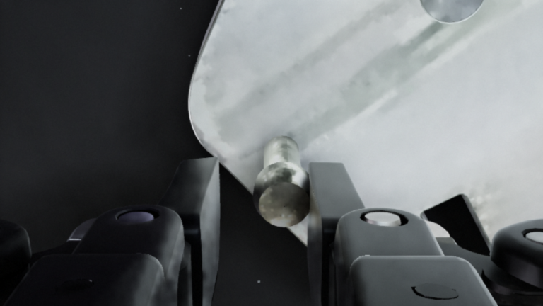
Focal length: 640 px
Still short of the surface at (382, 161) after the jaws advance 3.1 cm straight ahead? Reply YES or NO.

NO.

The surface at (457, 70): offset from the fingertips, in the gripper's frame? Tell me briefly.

Shift 4.0 cm right, 2.7 cm up and 0.8 cm forward.

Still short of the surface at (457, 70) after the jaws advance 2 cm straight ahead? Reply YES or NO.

NO.

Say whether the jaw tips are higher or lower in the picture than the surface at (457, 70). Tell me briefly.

The jaw tips are lower in the picture.

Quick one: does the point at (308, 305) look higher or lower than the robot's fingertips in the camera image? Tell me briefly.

The point at (308, 305) is lower in the camera image.

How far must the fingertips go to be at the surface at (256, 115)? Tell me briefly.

2.0 cm from the fingertips.

